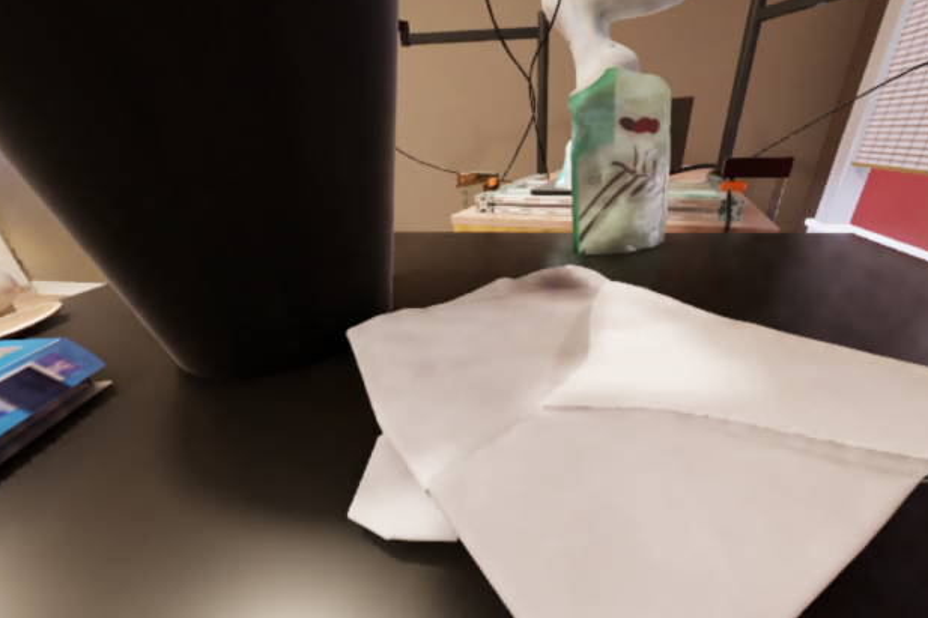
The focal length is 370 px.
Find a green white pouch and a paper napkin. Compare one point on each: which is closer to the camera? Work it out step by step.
Green white pouch: at (635, 170), depth ≈ 44.8 cm
Paper napkin: at (781, 387), depth ≈ 13.4 cm
Compare the depths: 13.4 < 44.8
Answer: paper napkin
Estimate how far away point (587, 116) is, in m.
0.42
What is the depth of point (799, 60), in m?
1.34
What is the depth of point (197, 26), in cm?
15.5
